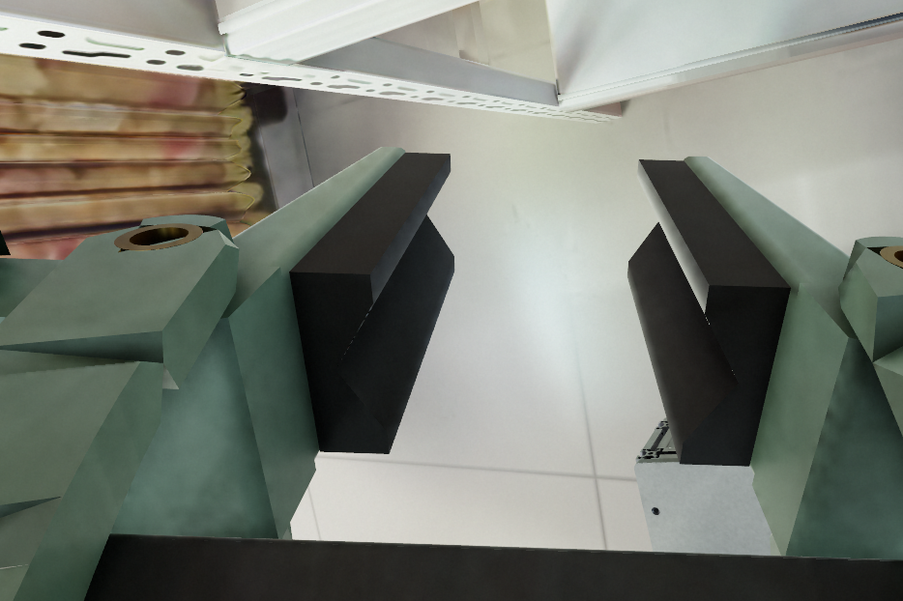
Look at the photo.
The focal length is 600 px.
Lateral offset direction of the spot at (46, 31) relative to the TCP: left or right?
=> left
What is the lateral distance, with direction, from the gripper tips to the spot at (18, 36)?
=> 24.1 cm to the left
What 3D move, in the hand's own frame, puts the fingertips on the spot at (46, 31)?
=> 22.8 cm to the left, then 2.2 cm up, then 19.5 cm forward
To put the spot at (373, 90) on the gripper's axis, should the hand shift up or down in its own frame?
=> down
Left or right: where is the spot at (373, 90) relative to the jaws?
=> left
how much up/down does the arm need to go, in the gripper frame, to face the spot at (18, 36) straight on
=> 2.0 cm up
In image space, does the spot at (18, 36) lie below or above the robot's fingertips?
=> above
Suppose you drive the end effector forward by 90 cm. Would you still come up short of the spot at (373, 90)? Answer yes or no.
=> no
